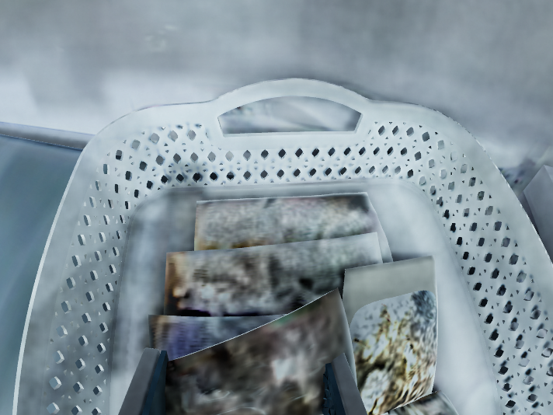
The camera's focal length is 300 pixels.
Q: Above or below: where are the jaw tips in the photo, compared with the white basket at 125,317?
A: below
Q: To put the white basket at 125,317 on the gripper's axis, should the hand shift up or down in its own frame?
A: down
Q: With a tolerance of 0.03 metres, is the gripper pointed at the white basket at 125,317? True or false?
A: false
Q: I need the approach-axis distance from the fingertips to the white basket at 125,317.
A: roughly 0.053 metres
